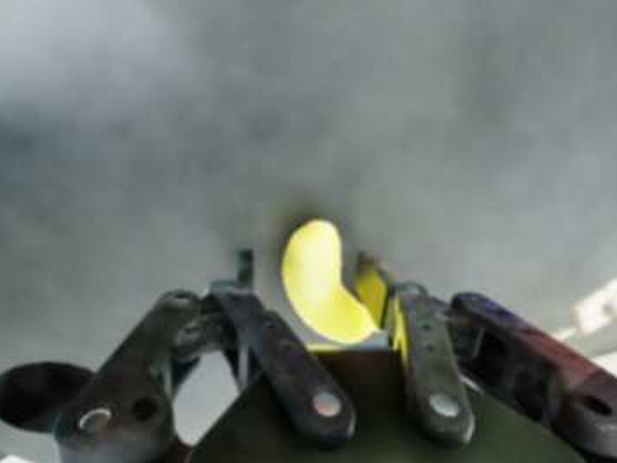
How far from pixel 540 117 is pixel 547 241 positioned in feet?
0.293

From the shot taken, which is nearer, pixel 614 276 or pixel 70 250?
pixel 70 250

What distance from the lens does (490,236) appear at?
21.8 cm

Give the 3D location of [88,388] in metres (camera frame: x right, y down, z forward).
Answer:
(-0.052, 0.036, 0.072)

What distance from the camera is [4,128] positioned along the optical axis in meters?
0.109

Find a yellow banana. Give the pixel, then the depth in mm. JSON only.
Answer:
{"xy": [320, 285], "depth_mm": 159}

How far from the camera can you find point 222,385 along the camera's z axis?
0.224m

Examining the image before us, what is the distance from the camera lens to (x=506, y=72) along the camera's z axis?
16.2cm

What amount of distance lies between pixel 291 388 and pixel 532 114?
0.178 metres

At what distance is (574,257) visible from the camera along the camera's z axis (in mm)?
251

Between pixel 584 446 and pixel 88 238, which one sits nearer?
pixel 584 446

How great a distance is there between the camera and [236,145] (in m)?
0.141

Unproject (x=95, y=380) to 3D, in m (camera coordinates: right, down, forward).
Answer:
(-0.052, 0.035, 0.074)

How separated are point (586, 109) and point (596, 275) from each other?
0.139m

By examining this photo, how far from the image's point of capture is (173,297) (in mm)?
110

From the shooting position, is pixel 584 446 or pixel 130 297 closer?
pixel 584 446

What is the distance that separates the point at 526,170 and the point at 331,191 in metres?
0.110

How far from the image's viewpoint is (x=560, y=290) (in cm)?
26.8
